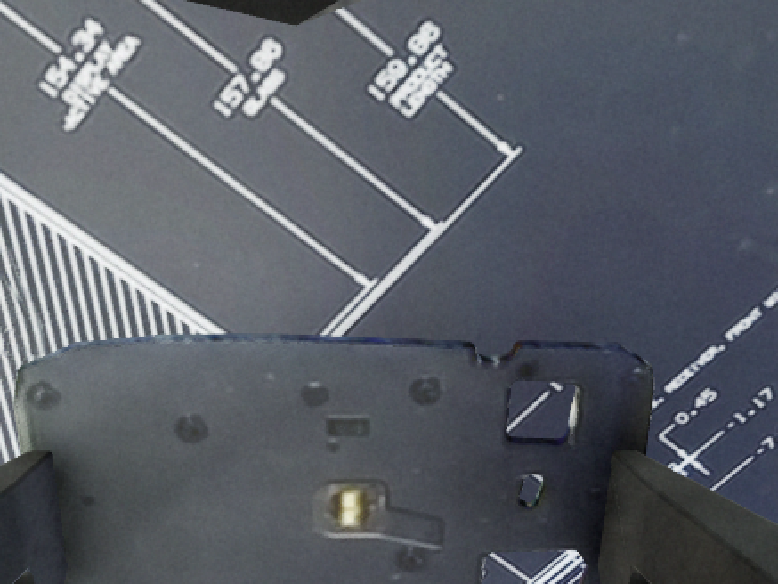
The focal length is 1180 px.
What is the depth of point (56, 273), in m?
0.159
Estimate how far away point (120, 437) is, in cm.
12.7
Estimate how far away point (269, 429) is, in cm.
12.6
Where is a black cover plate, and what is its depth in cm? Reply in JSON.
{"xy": [262, 486], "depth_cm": 13.0}
